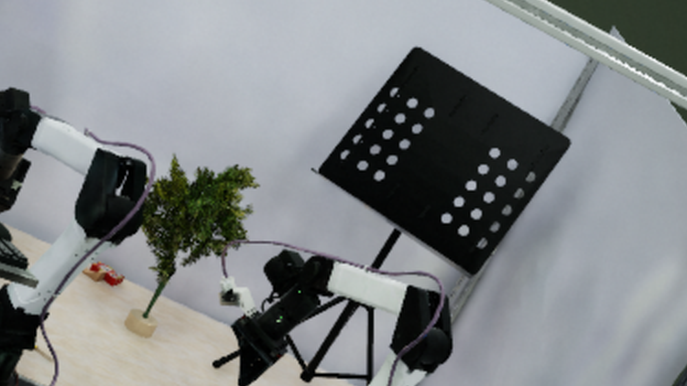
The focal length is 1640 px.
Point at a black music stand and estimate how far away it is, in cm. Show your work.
Location: (466, 130)
Edges: (357, 120), (507, 230)
Size in the image = sqrt((507 - 357)^2 + (230 - 120)^2) = 186 px
Physical size: about 39.2 cm
Distance = focal length * physical size / size in the image = 1640 * 39.2 / 186 = 345.6 cm
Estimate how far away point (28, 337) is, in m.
2.706
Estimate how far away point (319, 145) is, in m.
3.472
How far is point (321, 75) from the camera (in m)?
3.427
